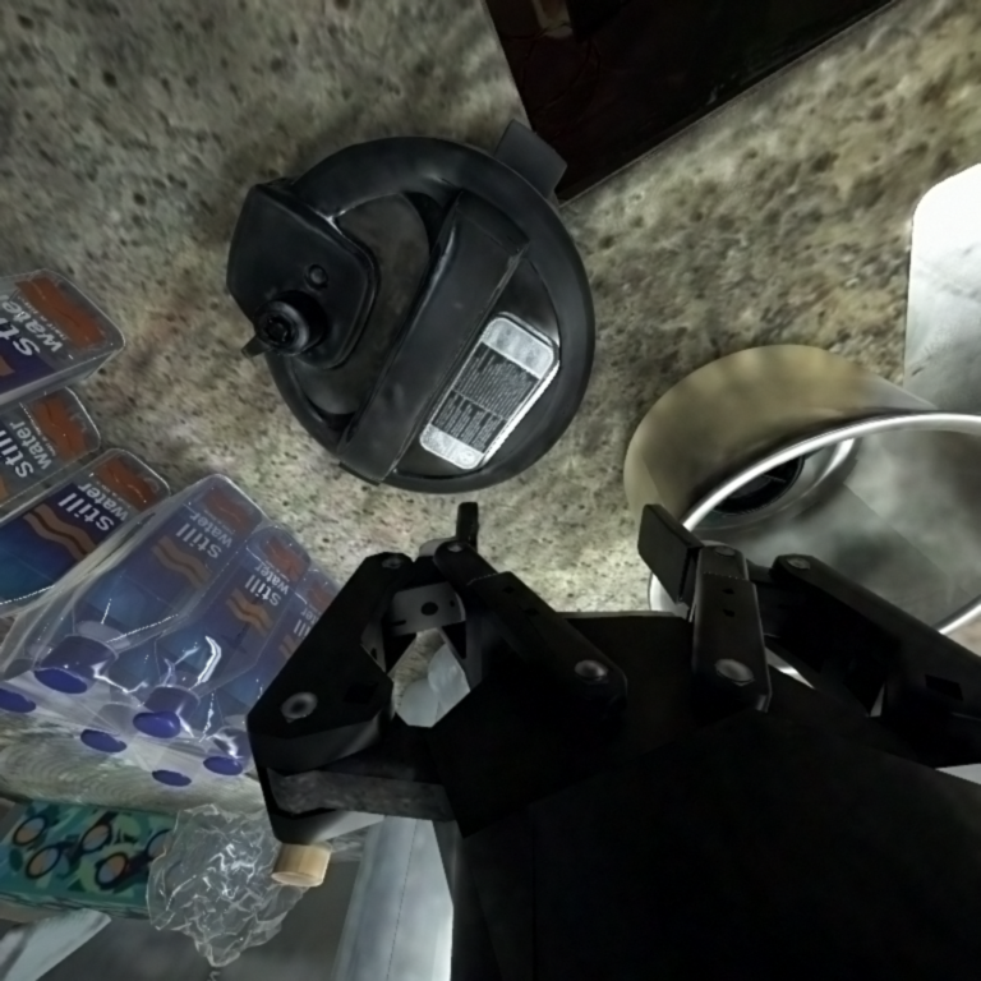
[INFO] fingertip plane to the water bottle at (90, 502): 6.1 in
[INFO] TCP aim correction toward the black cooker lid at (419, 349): 2.4 in to the left / 2.6 in up
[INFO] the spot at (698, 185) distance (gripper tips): 8.8 in
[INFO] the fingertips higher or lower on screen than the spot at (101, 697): higher
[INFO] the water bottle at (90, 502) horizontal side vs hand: left
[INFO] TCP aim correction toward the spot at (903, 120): 7.8 in to the right / 7.1 in up
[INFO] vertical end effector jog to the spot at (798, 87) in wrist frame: 7.6 in up
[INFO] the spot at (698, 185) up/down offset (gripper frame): 6.0 in up
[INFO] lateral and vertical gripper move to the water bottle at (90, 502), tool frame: 13.2 in to the left / 2.0 in down
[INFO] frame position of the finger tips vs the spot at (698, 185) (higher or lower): lower
